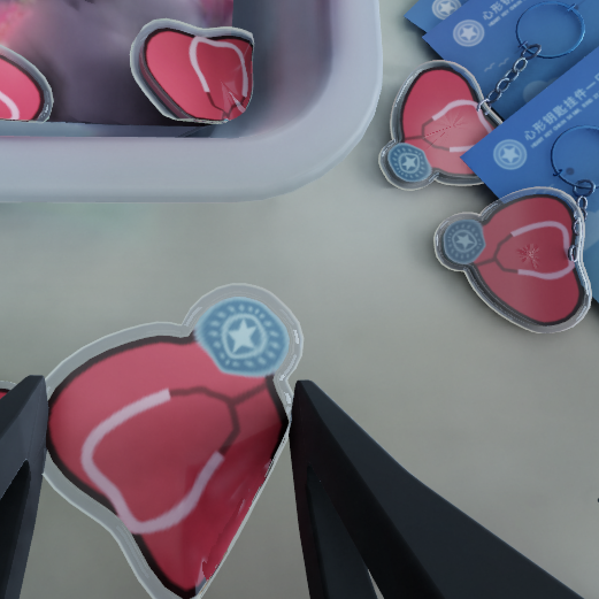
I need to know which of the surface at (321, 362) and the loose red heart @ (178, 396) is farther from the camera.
surface at (321, 362)
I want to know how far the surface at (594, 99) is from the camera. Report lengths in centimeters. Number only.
25.1
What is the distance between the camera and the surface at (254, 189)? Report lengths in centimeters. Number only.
14.9
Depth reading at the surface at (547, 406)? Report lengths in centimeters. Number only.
24.3
